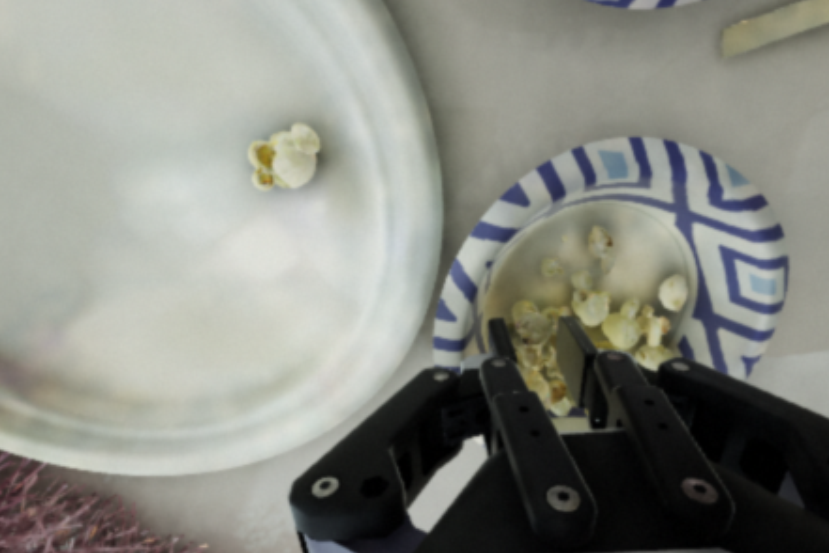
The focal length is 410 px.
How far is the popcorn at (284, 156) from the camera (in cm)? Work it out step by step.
Physical size ~ 2.2 cm
Edges: (250, 159), (315, 154)
Apparent size = sqrt((315 - 250)**2 + (159 - 154)**2) = 65 px
Depth = focal length * physical size / apparent size = 410 * 2.2 / 65 = 13.9 cm
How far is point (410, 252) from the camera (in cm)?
15.4
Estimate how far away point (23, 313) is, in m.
0.157
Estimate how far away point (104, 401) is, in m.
0.173
